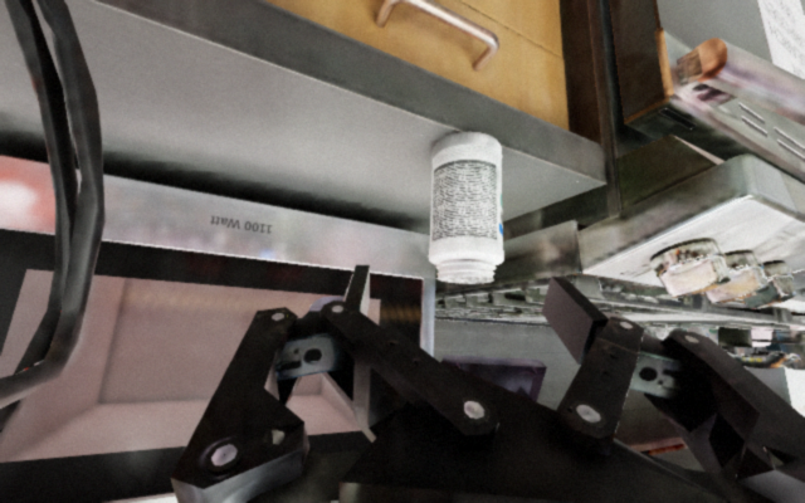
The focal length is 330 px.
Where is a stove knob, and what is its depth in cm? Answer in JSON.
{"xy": [687, 267], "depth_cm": 27.8}
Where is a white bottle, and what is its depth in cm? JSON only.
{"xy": [462, 193], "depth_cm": 22.5}
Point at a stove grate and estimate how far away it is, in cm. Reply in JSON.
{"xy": [497, 303], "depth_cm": 44.1}
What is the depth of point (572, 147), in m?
0.29
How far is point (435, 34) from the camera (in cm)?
28.9
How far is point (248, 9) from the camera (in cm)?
18.4
